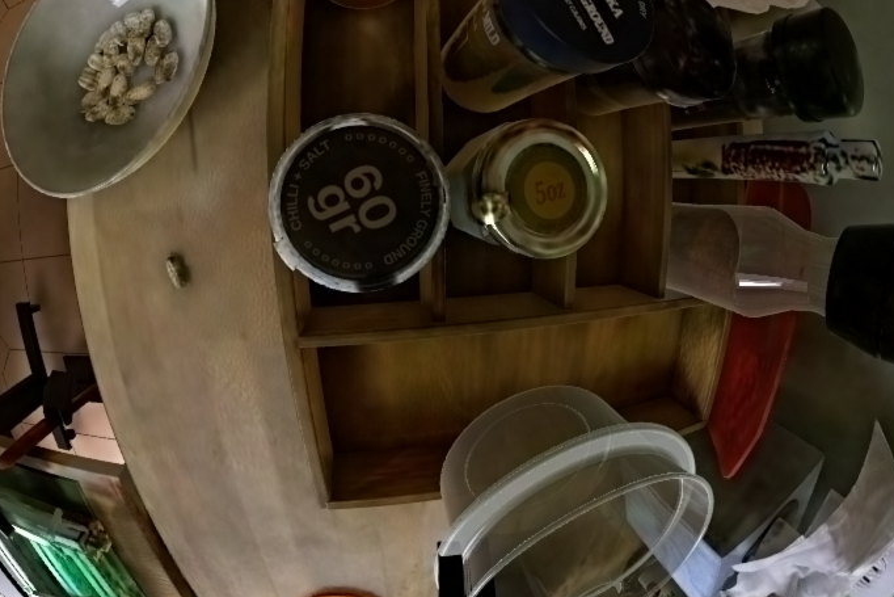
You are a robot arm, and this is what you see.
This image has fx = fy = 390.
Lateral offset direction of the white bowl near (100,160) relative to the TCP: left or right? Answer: left
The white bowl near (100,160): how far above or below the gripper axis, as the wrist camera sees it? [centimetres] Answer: up by 13.8 cm
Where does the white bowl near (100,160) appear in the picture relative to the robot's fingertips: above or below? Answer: above
